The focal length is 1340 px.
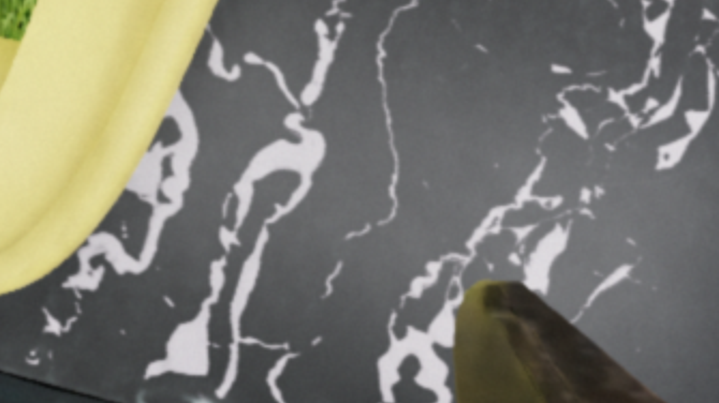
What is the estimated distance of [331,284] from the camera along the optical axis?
1.456 ft

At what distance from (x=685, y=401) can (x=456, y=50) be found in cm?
14.5

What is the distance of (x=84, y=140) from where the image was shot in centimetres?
32.7

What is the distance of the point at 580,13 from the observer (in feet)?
1.399

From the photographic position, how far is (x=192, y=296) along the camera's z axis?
1.449 ft

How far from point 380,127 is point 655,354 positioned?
12.1 cm

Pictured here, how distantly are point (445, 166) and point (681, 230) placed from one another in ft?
0.261

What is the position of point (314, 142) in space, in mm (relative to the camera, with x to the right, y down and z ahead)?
(-15, -19, 431)

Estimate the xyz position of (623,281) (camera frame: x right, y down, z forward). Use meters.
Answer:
(0.086, 0.027, 0.451)

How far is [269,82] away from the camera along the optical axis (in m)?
0.424

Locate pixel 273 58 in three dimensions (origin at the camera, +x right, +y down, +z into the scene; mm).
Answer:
(-27, -45, 423)

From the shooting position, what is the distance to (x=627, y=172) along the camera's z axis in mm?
441

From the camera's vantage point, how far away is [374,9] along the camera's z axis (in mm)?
421

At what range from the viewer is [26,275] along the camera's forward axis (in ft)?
1.134

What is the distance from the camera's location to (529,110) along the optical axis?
0.433m
